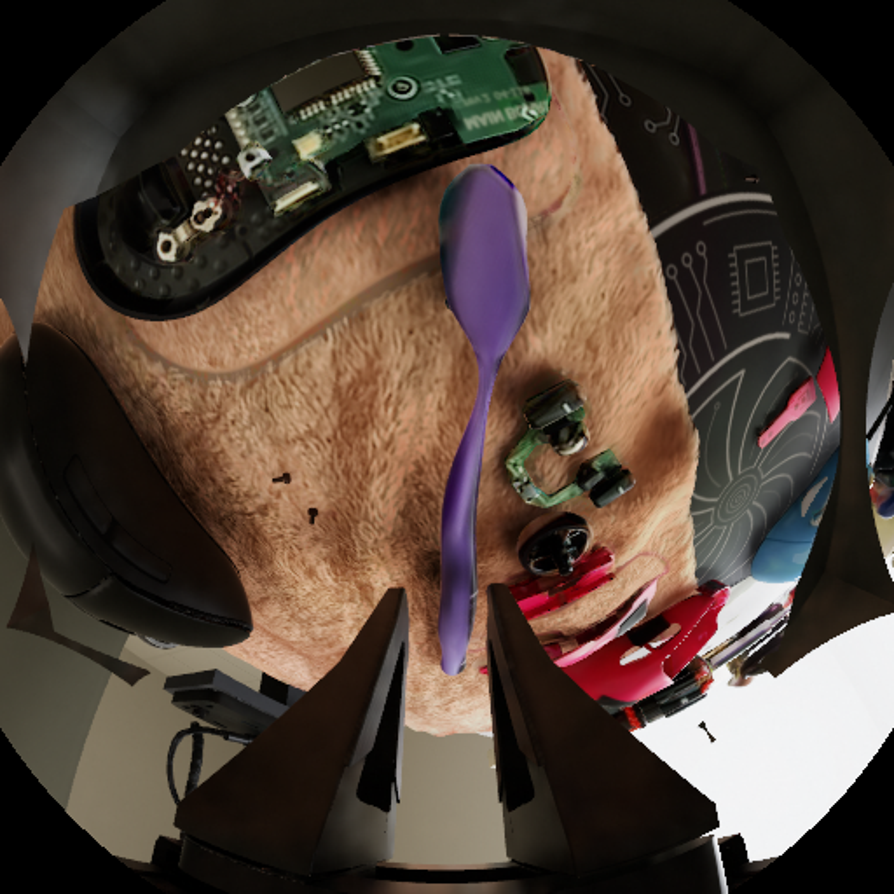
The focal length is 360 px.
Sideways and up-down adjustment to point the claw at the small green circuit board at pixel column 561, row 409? Adjust 26mm right and 54mm up.
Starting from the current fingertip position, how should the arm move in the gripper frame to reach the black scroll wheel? You'd move 35mm right, 12mm up and 12mm forward.
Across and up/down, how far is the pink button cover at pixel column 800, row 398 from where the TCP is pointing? Move 147mm right and 55mm up to align with the pink button cover at pixel column 800, row 398.
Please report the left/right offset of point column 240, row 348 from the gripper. Maybe 48mm left.
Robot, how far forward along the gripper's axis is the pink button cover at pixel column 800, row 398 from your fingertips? Around 31mm to go.
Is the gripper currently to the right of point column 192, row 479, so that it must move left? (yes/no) yes
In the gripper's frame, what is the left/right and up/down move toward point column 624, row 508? Go 55mm right and 19mm up.
